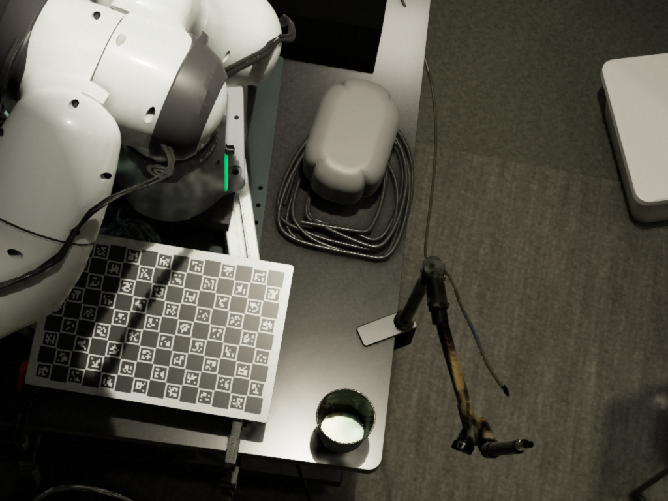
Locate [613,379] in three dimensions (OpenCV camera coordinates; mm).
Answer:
(507, 235, 2755)

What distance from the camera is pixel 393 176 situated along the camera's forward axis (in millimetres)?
2034

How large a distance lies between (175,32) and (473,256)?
62.44 inches

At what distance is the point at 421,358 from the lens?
9.023 ft

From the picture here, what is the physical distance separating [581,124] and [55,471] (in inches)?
47.26

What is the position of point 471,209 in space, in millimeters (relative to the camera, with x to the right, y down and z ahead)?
(261, -77, 2877)

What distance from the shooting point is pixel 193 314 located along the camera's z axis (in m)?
1.878

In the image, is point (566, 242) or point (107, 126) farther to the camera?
point (566, 242)

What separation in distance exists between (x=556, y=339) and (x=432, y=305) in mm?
1093

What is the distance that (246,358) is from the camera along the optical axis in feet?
6.122

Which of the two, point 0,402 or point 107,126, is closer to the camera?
point 107,126

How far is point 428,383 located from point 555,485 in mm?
286

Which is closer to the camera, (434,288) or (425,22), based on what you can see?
(434,288)

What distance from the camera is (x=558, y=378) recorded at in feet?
9.023

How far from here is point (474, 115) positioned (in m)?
2.960

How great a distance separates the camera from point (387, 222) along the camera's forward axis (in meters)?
2.017

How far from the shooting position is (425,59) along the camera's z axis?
215.2cm
